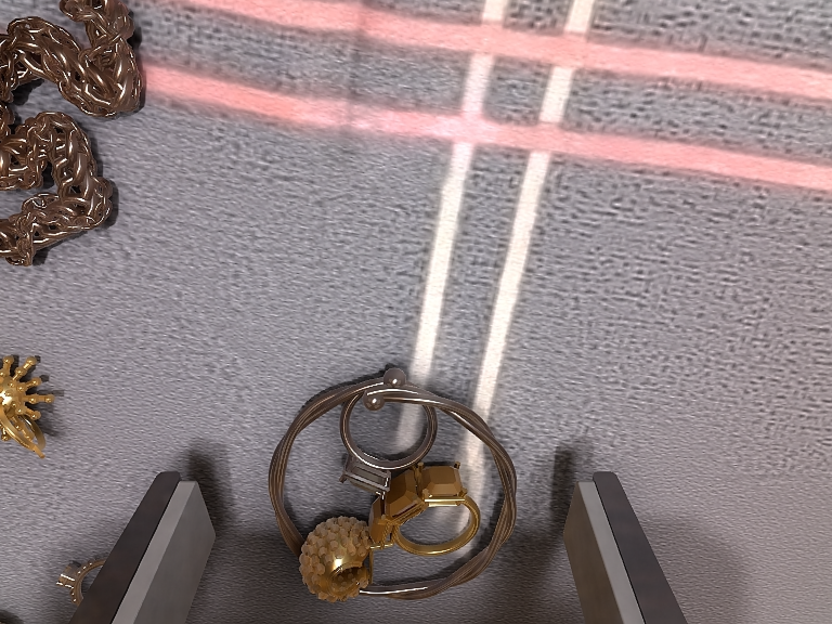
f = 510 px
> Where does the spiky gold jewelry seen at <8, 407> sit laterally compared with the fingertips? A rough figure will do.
Best guess: 7 cm to the left.
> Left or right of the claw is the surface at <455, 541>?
For the surface at <455, 541>, it's right.
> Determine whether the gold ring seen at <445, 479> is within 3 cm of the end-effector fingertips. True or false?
True
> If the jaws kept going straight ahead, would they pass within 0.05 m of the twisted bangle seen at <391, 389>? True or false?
True
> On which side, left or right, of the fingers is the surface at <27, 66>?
I'd say left.
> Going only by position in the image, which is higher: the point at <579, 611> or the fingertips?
In the image, the fingertips appear higher than the point at <579, 611>.
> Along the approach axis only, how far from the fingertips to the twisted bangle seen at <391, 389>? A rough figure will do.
Estimated 1 cm.
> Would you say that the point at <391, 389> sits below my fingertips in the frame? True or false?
False.
